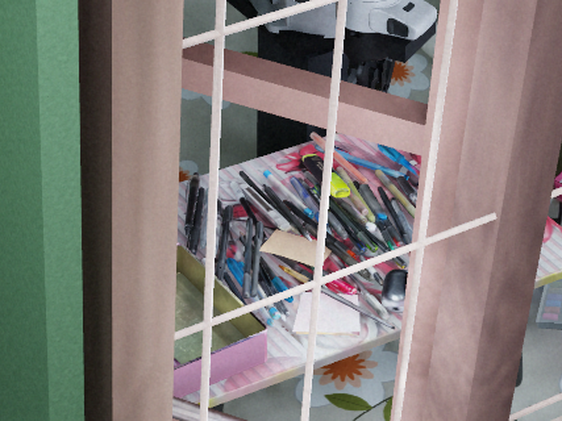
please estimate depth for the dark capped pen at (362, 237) 2.58 m
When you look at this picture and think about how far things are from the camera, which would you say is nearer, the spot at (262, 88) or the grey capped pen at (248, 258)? The spot at (262, 88)
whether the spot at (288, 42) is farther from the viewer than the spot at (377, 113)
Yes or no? Yes
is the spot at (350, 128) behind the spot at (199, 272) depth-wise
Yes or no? No
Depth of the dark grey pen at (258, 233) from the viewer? 2.55 m
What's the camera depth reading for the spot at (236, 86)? 1.81 m
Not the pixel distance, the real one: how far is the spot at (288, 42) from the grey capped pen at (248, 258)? 0.41 m
